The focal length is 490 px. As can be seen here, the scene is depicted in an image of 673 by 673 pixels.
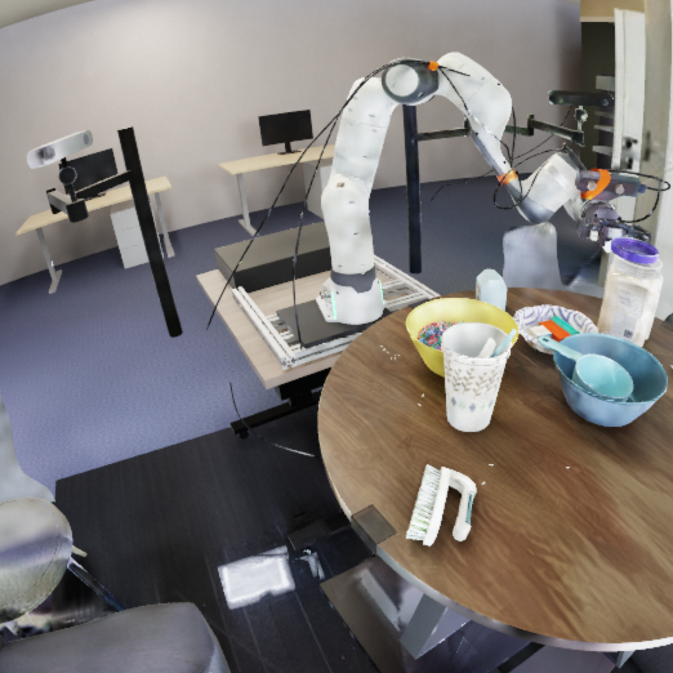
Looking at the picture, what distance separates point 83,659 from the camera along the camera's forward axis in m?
0.939

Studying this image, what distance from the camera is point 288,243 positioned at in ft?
5.907

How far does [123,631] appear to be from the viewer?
1.026m

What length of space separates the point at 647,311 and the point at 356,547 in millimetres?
1343

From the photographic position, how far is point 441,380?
726 millimetres

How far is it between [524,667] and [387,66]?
1.174 meters

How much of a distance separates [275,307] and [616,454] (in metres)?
1.161

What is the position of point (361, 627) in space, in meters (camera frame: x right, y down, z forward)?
(0.053, 0.538, 0.793)

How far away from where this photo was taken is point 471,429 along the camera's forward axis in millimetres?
621

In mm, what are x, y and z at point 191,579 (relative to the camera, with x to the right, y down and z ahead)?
(-532, 885, 1574)

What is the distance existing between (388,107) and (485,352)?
2.390 feet

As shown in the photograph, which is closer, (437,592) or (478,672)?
(437,592)

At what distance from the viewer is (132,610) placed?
44.50 inches

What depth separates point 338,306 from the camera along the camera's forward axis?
1290mm

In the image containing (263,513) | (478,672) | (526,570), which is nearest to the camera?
(526,570)

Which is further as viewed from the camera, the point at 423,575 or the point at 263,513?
the point at 263,513

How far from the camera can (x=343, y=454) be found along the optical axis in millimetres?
606

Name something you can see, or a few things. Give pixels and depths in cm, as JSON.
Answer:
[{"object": "patterned tall paper cup", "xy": [468, 384], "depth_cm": 57.8}, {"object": "chair", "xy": [12, 557], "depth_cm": 114.5}]
